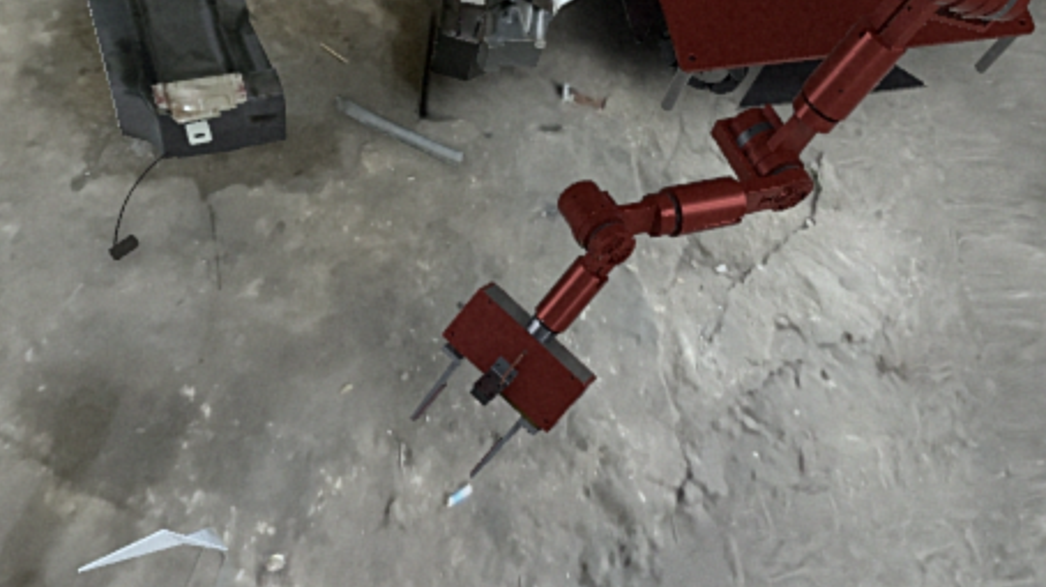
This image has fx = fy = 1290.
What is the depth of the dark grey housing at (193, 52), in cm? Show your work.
Actual size ≈ 20.4 cm
Edge pixels: (106, 75), (257, 37)
Size in the image = √((257 - 106)² + (75 - 37)²) = 156 px
Depth = focal length × actual size / size in the image = 1290 × 20.4 / 156 = 168.7 cm
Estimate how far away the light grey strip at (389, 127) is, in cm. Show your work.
Actual size ≈ 20.0 cm
Edge pixels: (334, 101), (460, 161)
Size in the image = √((460 - 334)² + (161 - 101)²) = 140 px
Depth = focal length × actual size / size in the image = 1290 × 20.0 / 140 = 184.3 cm
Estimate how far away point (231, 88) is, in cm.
171.2
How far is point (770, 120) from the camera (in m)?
1.59
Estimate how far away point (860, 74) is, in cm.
147.8
